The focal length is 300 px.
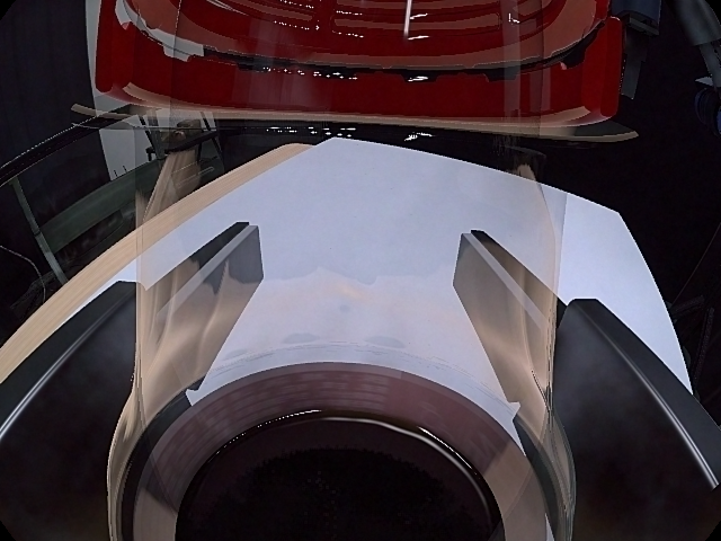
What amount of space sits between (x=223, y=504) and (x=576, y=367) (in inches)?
2.56

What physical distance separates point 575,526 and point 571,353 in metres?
0.03

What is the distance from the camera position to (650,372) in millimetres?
22

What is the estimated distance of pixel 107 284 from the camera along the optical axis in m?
0.20

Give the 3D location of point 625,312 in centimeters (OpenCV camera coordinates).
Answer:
(23.1, 3.7, 19.0)

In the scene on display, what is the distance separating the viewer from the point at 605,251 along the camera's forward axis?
258mm

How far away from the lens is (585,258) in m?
0.25

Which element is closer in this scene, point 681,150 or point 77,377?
point 77,377

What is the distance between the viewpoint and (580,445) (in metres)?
0.03

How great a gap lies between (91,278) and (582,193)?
1556 millimetres

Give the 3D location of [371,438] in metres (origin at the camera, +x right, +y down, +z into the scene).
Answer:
(0.002, 0.038, 0.061)

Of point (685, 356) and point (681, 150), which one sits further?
point (685, 356)

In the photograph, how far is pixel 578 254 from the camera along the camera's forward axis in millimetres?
251

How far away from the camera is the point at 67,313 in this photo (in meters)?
0.19

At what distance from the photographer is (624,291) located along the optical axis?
0.689 ft

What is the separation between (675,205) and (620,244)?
1294 mm

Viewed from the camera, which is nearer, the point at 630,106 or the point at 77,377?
the point at 77,377

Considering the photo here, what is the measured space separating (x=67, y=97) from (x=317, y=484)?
2027 mm

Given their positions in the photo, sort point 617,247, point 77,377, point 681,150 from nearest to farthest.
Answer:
1. point 77,377
2. point 617,247
3. point 681,150

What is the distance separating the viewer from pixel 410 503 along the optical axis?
0.04m

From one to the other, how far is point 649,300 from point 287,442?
33.3 centimetres

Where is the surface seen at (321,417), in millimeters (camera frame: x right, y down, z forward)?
(-9, 35, 65)

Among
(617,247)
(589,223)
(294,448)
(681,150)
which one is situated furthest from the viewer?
(681,150)
